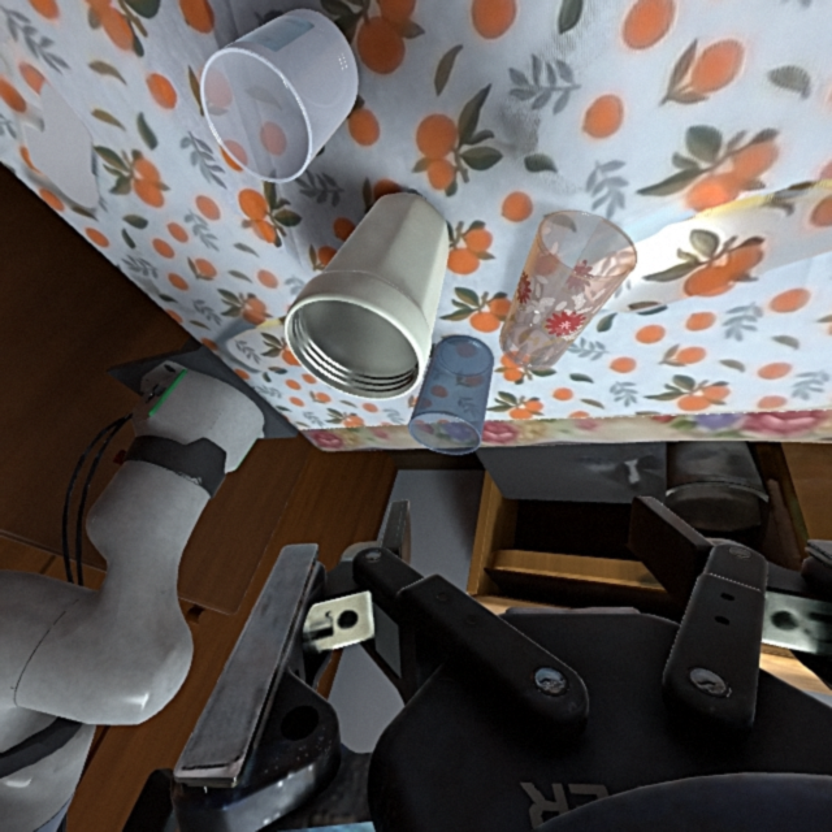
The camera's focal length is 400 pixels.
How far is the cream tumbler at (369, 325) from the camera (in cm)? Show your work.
True size ≈ 14.3 cm
Edges: (321, 381), (448, 233)
Size in the image = sqrt((448 - 321)^2 + (381 - 233)^2) = 195 px
Distance from the camera = focal length * true size / size in the image = 400 * 14.3 / 195 = 29.3 cm
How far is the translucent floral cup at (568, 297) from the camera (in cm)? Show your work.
True size ≈ 5.9 cm
Edges: (526, 262), (592, 317)
Size in the image = sqrt((592 - 526)^2 + (317 - 262)^2) = 86 px
Distance from the camera = focal length * true size / size in the image = 400 * 5.9 / 86 = 27.4 cm
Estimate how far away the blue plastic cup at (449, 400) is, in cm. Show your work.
True size ≈ 11.4 cm
Edges: (441, 452), (461, 335)
Size in the image = sqrt((461 - 441)^2 + (452 - 335)^2) = 119 px
Distance from the camera = focal length * true size / size in the image = 400 * 11.4 / 119 = 38.3 cm
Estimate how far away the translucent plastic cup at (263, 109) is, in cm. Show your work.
True size ≈ 9.1 cm
Edges: (214, 137), (354, 59)
Size in the image = sqrt((354 - 214)^2 + (137 - 59)^2) = 160 px
Distance from the camera = focal length * true size / size in the image = 400 * 9.1 / 160 = 22.8 cm
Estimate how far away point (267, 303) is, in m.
0.425
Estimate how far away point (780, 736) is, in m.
0.062
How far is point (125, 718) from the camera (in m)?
0.395
